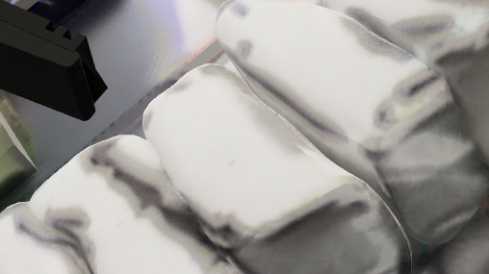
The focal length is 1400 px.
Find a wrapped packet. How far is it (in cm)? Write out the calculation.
Position in the image: (212, 147)
Edge pixels: (213, 245), (324, 155)
Apparent span = √((324 − 213)² + (245 − 155)²) = 143 px
Physical span ≈ 6.3 cm
Distance from the camera = focal length × physical span ÷ apparent span = 1400 × 6.3 ÷ 143 = 61.7 cm
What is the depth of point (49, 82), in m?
0.256
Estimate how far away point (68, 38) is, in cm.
25.4
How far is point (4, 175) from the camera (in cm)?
113.6
